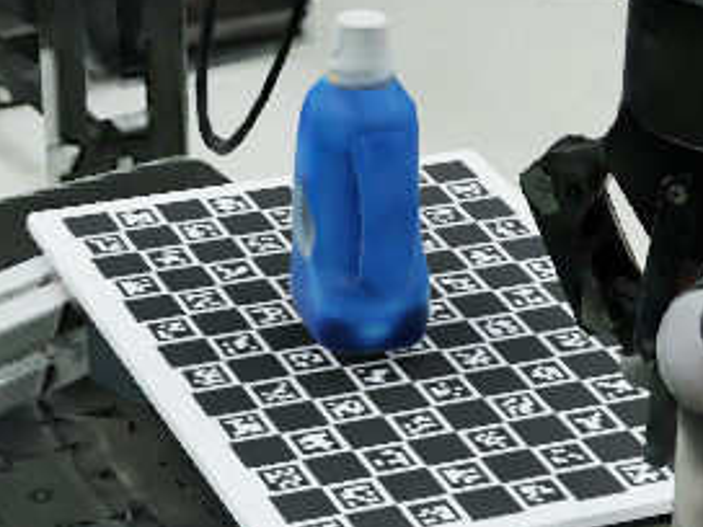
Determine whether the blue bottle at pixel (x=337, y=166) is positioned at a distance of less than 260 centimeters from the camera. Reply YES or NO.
YES
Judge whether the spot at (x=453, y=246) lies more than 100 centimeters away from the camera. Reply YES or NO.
YES
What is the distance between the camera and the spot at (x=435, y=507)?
Maybe 105.5 centimeters.
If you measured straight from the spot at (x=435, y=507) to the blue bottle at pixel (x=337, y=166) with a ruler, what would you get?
Around 14.5 centimeters.
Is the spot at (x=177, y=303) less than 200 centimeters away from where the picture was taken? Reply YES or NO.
YES
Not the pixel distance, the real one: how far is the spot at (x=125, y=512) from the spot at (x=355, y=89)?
I'd say 18.4 centimeters.
